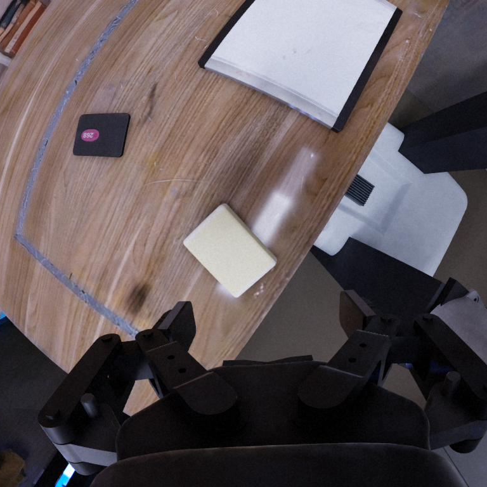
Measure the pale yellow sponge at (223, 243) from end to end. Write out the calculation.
True size ≈ 10.3 cm
Edges: (202, 221), (257, 280)
Apparent size = √((257 - 202)² + (280 - 221)²) = 81 px
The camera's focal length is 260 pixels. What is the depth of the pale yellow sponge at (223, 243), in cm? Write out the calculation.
Depth = focal length × true size / apparent size = 260 × 10.3 / 81 = 33.1 cm
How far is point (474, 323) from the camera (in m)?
0.282
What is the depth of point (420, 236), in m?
0.857
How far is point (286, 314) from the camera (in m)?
1.288
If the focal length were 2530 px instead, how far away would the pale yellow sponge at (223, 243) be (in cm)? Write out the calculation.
Depth = focal length × true size / apparent size = 2530 × 10.3 / 81 = 321.7 cm
